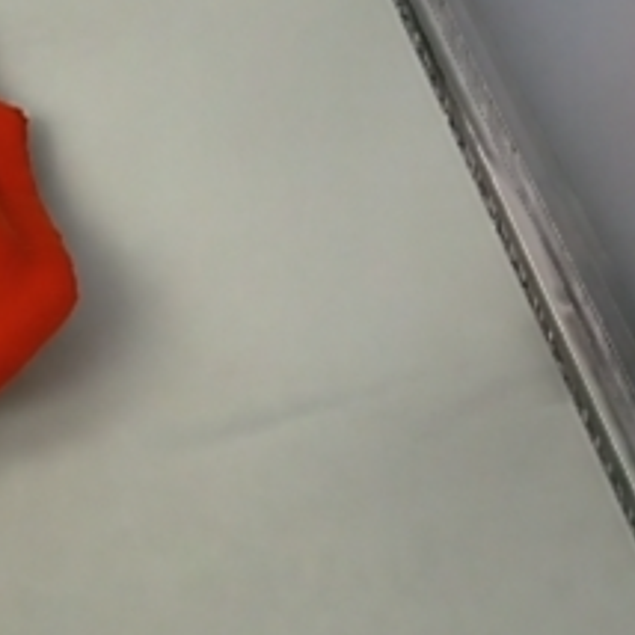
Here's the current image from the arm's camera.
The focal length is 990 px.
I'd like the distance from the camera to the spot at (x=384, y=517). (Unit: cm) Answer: ~40.5 centimeters
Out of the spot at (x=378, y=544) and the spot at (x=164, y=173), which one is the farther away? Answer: The spot at (x=164, y=173)
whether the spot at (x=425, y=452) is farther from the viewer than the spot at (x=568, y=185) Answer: No
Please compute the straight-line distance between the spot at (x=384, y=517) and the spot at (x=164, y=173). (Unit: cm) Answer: ~19.1 centimeters
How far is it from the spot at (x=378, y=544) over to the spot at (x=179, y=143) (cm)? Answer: ~21.3 centimeters
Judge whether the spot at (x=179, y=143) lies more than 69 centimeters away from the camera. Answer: No
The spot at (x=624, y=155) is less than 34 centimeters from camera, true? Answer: No
